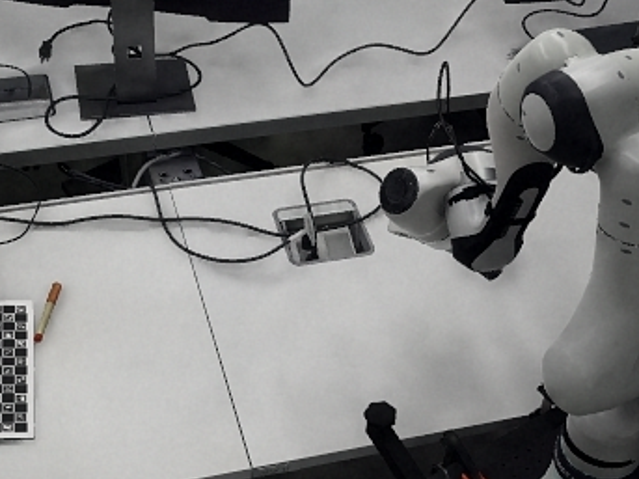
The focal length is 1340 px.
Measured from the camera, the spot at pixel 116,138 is 2.65m away.
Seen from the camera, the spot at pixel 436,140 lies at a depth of 3.89m.
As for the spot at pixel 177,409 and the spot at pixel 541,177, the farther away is the spot at pixel 177,409.
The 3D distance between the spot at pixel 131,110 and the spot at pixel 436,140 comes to 1.38m.
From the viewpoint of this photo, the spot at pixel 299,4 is 3.04m away.
